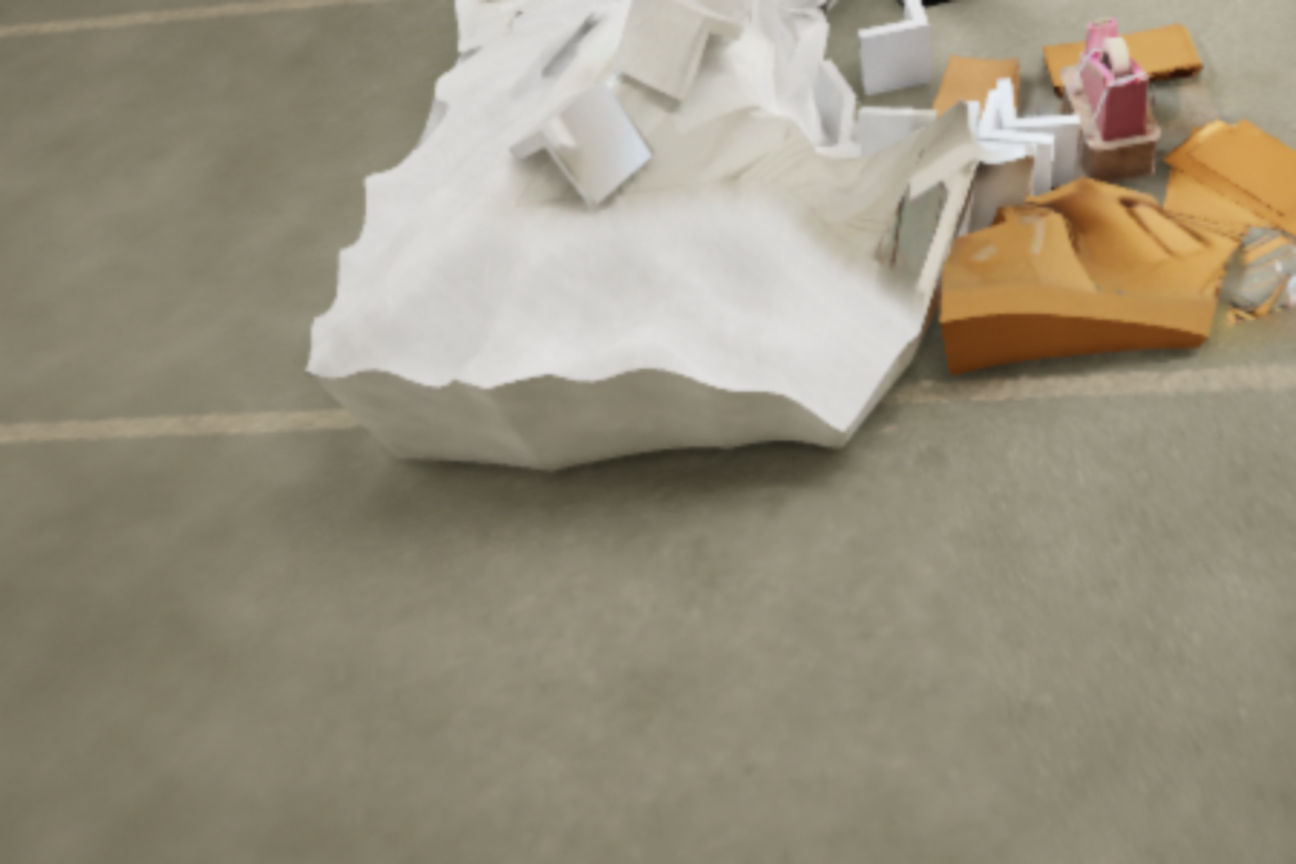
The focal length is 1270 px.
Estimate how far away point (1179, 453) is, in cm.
174.5
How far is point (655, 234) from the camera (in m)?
1.74
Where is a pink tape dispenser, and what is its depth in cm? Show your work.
Pixel: (1090, 87)
Edge pixels: (1088, 32), (1125, 181)
Apparent size = sqrt((1125 - 1088)^2 + (181 - 32)^2) = 154 px
Actual size ≈ 24.6 cm
Distance = focal length * actual size / apparent size = 1270 * 24.6 / 154 = 202.9 cm
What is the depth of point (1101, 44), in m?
2.02
